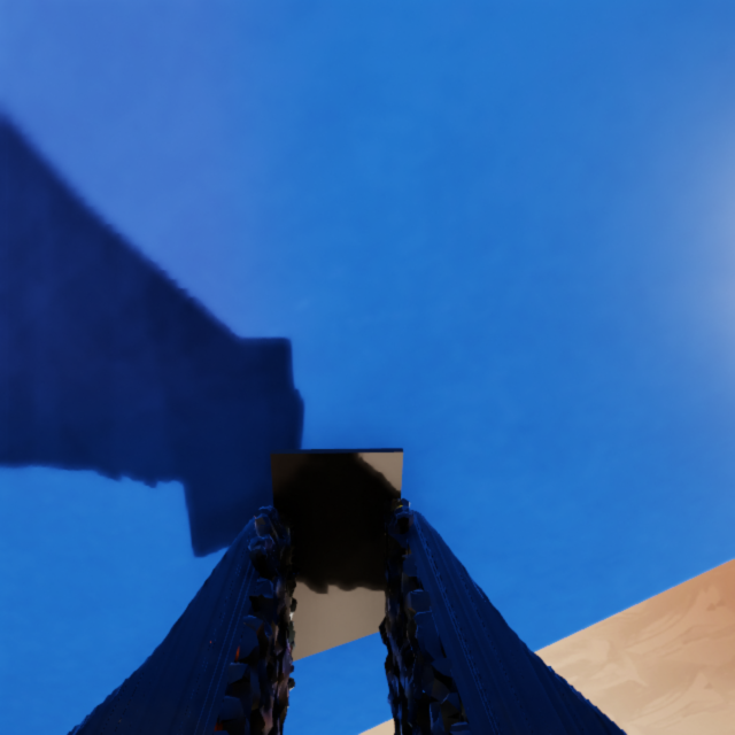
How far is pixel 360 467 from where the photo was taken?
0.305 ft

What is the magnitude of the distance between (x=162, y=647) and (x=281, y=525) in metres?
0.027

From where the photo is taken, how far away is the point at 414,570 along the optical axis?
7.9 cm

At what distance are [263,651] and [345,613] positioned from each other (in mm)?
39

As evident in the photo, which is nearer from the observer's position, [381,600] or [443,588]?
[443,588]

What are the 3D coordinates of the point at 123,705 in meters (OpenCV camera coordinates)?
(-0.018, 0.025, 0.056)

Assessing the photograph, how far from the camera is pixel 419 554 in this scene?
83 millimetres

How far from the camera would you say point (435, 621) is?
2.68 inches

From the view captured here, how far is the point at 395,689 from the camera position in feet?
0.291

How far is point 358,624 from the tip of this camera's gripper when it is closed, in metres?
0.016

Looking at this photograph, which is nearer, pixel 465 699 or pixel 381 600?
pixel 465 699

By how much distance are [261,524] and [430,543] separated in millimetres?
19

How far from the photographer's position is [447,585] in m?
0.075

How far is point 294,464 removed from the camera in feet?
0.302

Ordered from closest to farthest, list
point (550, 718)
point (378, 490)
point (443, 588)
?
point (550, 718) < point (443, 588) < point (378, 490)

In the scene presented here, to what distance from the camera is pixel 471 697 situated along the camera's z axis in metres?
0.057

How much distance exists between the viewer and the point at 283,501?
9.5 centimetres

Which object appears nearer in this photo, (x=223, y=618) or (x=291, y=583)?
(x=223, y=618)

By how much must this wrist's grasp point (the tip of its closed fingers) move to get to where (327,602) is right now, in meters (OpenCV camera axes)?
(-0.002, 0.009, 0.005)

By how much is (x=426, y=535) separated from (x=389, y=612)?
0.034 feet

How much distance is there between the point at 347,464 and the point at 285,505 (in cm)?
1.0

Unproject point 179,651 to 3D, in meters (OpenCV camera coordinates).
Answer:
(-0.016, 0.024, 0.063)

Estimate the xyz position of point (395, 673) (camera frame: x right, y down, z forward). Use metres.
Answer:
(0.003, 0.035, 0.086)

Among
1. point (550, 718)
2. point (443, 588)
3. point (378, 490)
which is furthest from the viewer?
point (378, 490)

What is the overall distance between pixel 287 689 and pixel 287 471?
0.084ft
